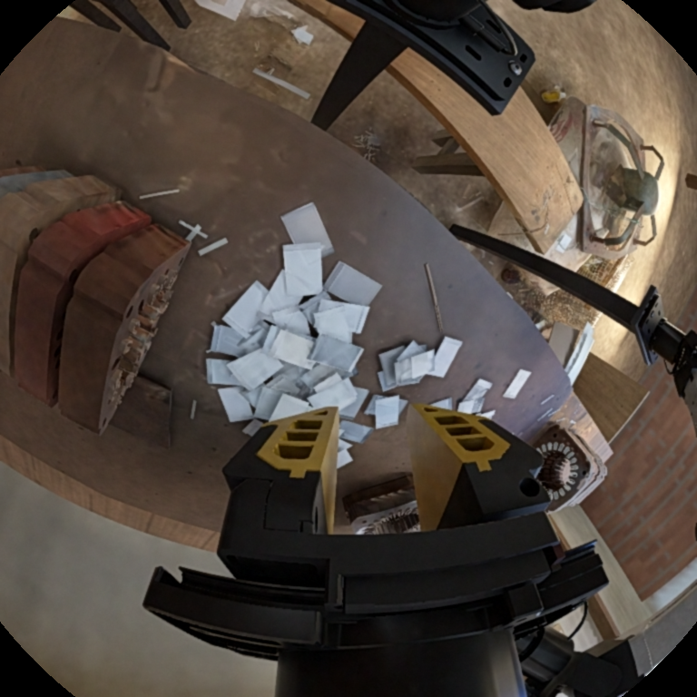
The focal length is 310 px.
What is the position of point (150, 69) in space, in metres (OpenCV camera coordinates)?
(-0.140, -0.198, 0.117)

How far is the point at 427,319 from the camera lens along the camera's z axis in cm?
27.2

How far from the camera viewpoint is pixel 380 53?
7.29 inches

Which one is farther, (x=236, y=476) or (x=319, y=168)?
(x=319, y=168)

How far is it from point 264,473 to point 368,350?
0.701ft

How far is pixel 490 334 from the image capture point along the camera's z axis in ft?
0.975

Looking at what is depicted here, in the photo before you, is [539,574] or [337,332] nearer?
[539,574]

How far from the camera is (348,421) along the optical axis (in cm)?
31.6

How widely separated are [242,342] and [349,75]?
1.079ft

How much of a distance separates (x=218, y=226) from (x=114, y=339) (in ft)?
0.389

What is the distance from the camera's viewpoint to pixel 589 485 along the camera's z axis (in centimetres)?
39.1

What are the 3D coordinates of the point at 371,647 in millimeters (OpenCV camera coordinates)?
(4, 51, 34)

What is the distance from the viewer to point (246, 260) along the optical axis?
21.2 centimetres

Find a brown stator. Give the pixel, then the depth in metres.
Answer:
(561,438), 0.406 metres

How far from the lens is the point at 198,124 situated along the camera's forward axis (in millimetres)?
152

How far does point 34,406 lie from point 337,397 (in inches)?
14.59

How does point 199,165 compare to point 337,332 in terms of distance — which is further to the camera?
point 337,332

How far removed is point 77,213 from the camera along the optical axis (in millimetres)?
105
